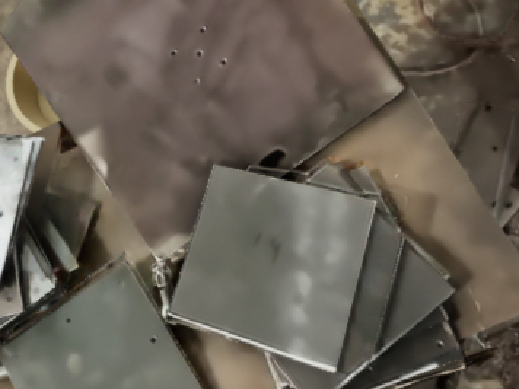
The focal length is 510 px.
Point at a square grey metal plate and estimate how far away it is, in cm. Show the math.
Position in the image: (236, 273)
Edges: (188, 245), (355, 286)
Apparent span = sqrt((355 - 188)**2 + (286 - 245)**2) = 172 px
True span ~ 12.4 cm
Distance from the camera = focal length * true span / apparent span = 510 * 12.4 / 172 = 36.8 cm
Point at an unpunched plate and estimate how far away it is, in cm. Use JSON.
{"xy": [413, 281], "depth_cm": 34.9}
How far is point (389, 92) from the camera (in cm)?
40.3
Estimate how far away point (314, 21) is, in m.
0.405
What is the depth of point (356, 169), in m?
0.387
